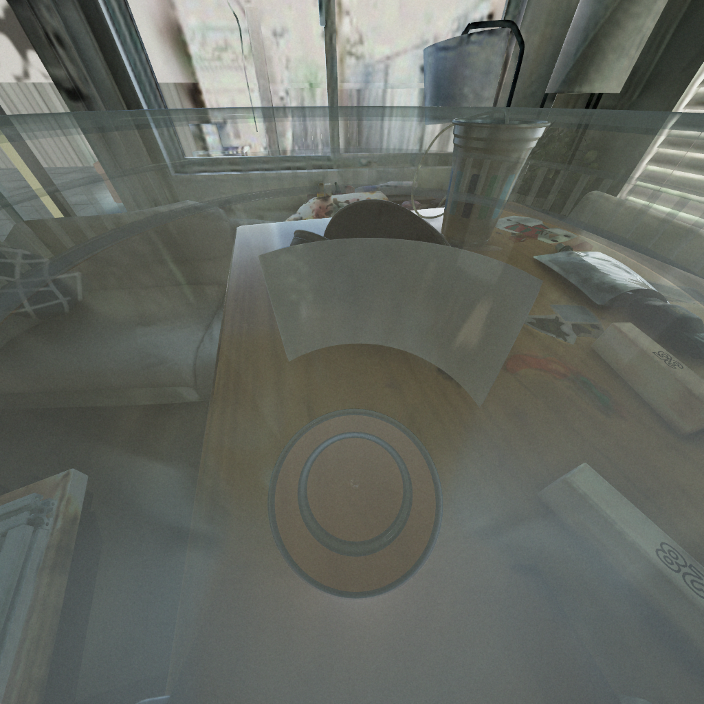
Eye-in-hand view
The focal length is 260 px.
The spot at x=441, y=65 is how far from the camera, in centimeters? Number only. 107.9
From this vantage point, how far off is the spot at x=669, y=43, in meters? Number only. 0.962
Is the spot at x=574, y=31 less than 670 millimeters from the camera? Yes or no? no
